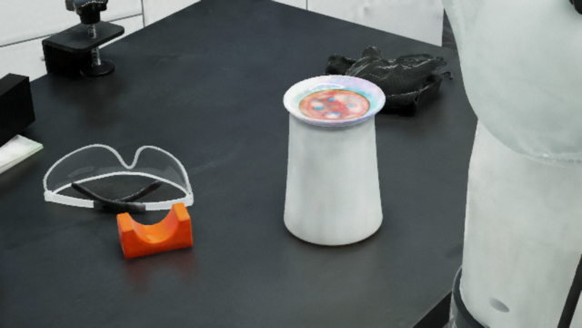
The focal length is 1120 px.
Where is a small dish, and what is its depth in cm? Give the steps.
Pixel: (350, 97)
Opposite edges: (283, 101), (385, 101)
Apparent size = 385 - 283 = 102 px
True size ≈ 8.8 cm
Distance = focal length * true size / apparent size = 1120 * 8.8 / 102 = 96.6 cm
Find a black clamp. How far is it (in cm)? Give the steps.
Pixel: (78, 37)
Opposite edges: (45, 38), (114, 38)
Apparent size = 114 - 45 = 69 px
True size ≈ 8.0 cm
Distance = focal length * true size / apparent size = 1120 * 8.0 / 69 = 129.9 cm
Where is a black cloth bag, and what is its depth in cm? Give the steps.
Pixel: (412, 88)
Opposite edges: (326, 67), (440, 86)
Apparent size = sqrt((440 - 326)^2 + (86 - 67)^2) = 116 px
True size ≈ 13.2 cm
Distance = focal length * true size / apparent size = 1120 * 13.2 / 116 = 127.4 cm
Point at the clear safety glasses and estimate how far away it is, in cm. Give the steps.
Pixel: (85, 168)
Opposite edges: (44, 176), (188, 179)
Apparent size = sqrt((188 - 44)^2 + (179 - 176)^2) = 144 px
True size ≈ 13.6 cm
Distance = focal length * true size / apparent size = 1120 * 13.6 / 144 = 105.8 cm
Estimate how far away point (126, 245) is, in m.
0.981
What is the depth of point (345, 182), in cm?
96.9
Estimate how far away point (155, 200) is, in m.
1.070
